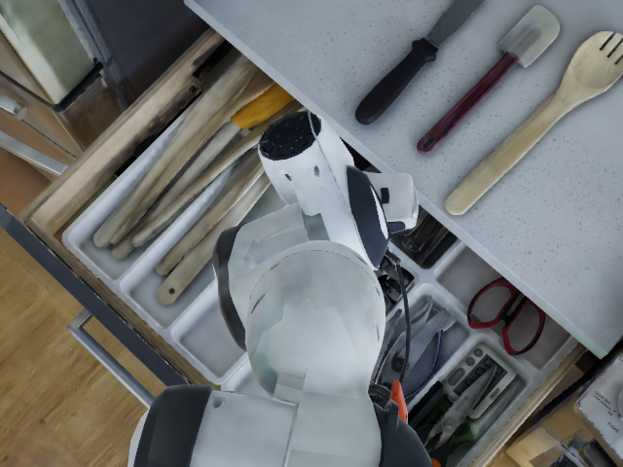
| lens-to-spot at pixel (31, 314) distance | 2.24 m |
| lens-to-light wooden spork at (593, 68) distance | 1.35 m |
| lens-to-wooden utensil at (242, 173) distance | 1.46 m |
| lens-to-dark utensil at (426, 232) distance | 1.46 m |
| lens-to-wooden turner at (202, 114) distance | 1.48 m |
| lens-to-spot at pixel (503, 46) distance | 1.36 m |
